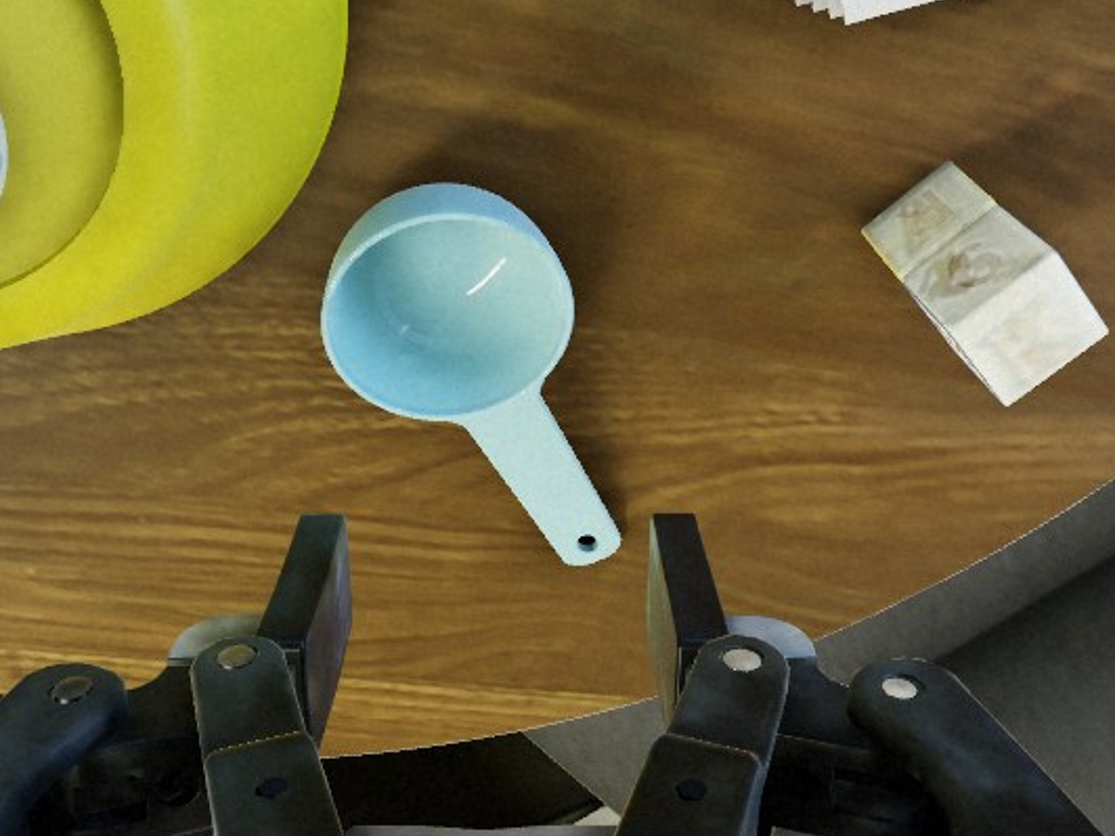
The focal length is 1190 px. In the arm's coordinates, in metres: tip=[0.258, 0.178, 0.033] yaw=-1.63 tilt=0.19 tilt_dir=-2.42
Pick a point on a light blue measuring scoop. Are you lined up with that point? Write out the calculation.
Light blue measuring scoop: at (441, 290)
Spot straight below the gripper: (449, 245)
Offset right in the image ≈ -0.003 m
Offset up in the image ≈ -0.014 m
Image right, in the arm's axes = (cos(yaw), sin(yaw)) = (cos(-1.63), sin(-1.63)) = (-0.059, -0.998)
Image up, in the arm's axes = (-sin(yaw), cos(yaw)) = (0.998, -0.059)
Move = offset right · image right + offset up · image up = -0.003 · (-0.059, -0.998) + (-0.014) · (0.998, -0.059) = (-0.014, 0.004) m
Target = tip + move = (0.258, 0.178) + (-0.014, 0.004) = (0.244, 0.182) m
Distance to move = √((-0.014)² + 0.004²) = 0.015 m
Lined up (within 0.02 m)? 0.015 < 0.02, so yes
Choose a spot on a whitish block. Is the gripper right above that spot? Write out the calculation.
Whitish block: at (1002, 334)
Spot straight below the gripper: (449, 245)
Offset right in the image ≈ 0.126 m
Offset up in the image ≈ -0.007 m
Image right, in the arm's axes = (cos(yaw), sin(yaw)) = (cos(-1.63), sin(-1.63)) = (-0.059, -0.998)
Image up, in the arm's axes = (-sin(yaw), cos(yaw)) = (0.998, -0.059)
Move = offset right · image right + offset up · image up = 0.126 · (-0.059, -0.998) + (-0.007) · (0.998, -0.059) = (-0.014, -0.125) m
Target = tip + move = (0.258, 0.178) + (-0.014, -0.125) = (0.244, 0.053) m
Distance to move = √((-0.014)² + (-0.125)²) = 0.126 m
Lined up (within 0.02 m)? 0.126 ≥ 0.02, so no
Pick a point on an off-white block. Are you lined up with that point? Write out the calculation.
Off-white block: at (942, 189)
Spot straight below the gripper: (449, 245)
Offset right in the image ≈ 0.130 m
Offset up in the image ≈ 0.011 m
Image right, in the arm's axes = (cos(yaw), sin(yaw)) = (cos(-1.63), sin(-1.63)) = (-0.059, -0.998)
Image up, in the arm's axes = (-sin(yaw), cos(yaw)) = (0.998, -0.059)
Move = offset right · image right + offset up · image up = 0.130 · (-0.059, -0.998) + 0.011 · (0.998, -0.059) = (0.003, -0.130) m
Target = tip + move = (0.258, 0.178) + (0.003, -0.130) = (0.261, 0.048) m
Distance to move = √(0.003² + (-0.130)²) = 0.130 m
Lined up (within 0.02 m)? 0.130 ≥ 0.02, so no
